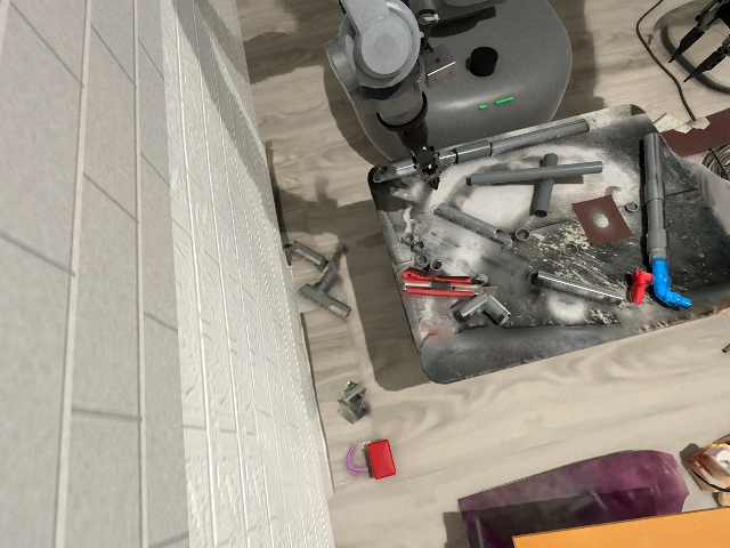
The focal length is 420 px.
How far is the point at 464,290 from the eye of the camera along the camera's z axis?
0.736 m

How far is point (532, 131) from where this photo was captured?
2.765 feet

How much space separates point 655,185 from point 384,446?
28.51 inches

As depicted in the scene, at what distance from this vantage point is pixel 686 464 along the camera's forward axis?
838mm

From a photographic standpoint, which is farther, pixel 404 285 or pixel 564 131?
pixel 564 131

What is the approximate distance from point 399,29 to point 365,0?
0.044 meters

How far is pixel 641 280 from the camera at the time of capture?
2.316 ft

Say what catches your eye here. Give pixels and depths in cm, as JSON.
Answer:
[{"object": "thick grey pipe", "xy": [529, 138], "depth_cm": 83.4}, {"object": "brown sandpaper", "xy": [617, 233], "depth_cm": 76.5}, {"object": "red block", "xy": [383, 469], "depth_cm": 84.5}, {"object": "grey elbow fitting", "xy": [481, 304], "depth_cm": 70.7}]

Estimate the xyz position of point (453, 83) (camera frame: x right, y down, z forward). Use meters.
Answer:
(0.200, -0.429, 0.939)

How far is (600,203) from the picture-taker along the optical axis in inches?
31.19

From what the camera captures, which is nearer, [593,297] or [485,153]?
[593,297]

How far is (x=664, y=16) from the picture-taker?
4.289 feet

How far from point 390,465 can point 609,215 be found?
0.649 m

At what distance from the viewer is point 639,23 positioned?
4.349 feet

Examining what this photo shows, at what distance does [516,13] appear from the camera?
3.315 feet

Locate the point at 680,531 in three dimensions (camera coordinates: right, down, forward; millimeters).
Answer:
(446, 364, 588)

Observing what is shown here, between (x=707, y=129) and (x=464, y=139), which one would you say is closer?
(x=464, y=139)
